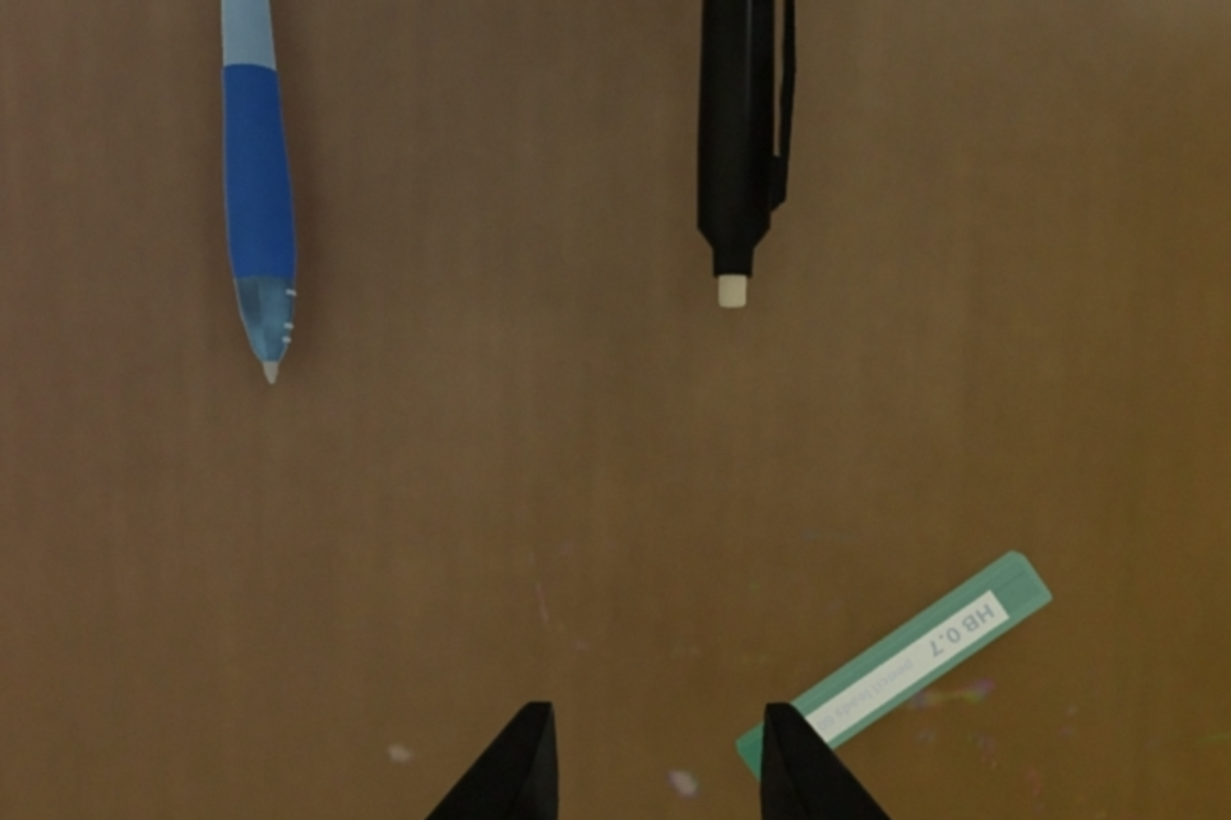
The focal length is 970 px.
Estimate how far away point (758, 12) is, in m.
0.137
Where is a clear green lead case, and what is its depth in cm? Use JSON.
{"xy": [854, 690], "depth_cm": 18.4}
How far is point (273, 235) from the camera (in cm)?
17.4
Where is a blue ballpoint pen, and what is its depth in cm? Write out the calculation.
Position in the image: (246, 87)
Edge pixels: (225, 193), (290, 188)
Size in the image = sqrt((290 - 225)^2 + (193 - 188)^2) = 65 px
True size: about 1.1 cm
Depth = focal length * true size / size in the image = 970 * 1.1 / 65 = 16.4 cm
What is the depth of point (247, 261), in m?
0.173
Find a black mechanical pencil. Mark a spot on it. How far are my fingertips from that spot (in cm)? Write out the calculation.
Where the fingertips would meet: pixel (659, 743), depth: about 11.3 cm
Black mechanical pencil: pixel (741, 171), depth: about 13.8 cm
Forward = object depth - fingertip depth = 13.8 - 11.3 = 2.5 cm
Right of the fingertips: about 1.1 cm
Down from the fingertips: about -7.5 cm
Distance = sqrt(forward^2 + right^2 + down^2) = sqrt(2.5^2 + 1.1^2 + (-7.5)^2) = 8.0 cm
